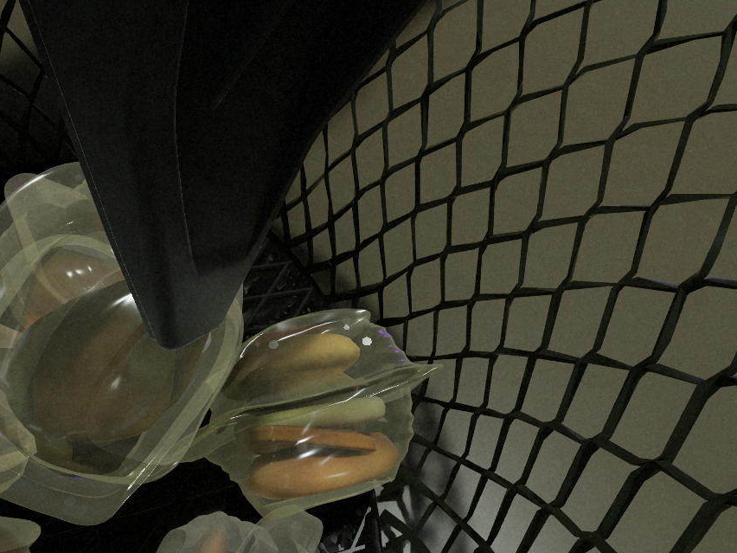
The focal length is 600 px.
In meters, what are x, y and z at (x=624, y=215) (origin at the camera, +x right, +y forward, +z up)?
(0.080, 0.185, 0.019)

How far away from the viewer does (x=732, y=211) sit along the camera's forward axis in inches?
2.54

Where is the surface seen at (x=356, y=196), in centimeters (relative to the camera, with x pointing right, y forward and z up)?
(-0.2, 12.7, 1.7)

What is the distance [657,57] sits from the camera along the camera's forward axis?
24.3cm

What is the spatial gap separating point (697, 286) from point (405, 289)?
0.095 m

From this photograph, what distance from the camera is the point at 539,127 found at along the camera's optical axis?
0.205 m

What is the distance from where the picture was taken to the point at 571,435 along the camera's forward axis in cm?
7.8

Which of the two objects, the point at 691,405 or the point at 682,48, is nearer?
the point at 691,405

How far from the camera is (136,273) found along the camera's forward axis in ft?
0.184

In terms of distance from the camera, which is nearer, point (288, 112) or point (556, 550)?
point (288, 112)

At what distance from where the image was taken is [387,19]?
6.5 cm

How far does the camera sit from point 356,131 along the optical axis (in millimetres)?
122

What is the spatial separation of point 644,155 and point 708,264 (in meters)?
0.154

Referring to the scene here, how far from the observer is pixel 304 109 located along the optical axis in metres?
0.069

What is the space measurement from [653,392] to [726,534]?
0.110ft

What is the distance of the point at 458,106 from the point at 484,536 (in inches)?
5.47

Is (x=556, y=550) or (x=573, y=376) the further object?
(x=556, y=550)
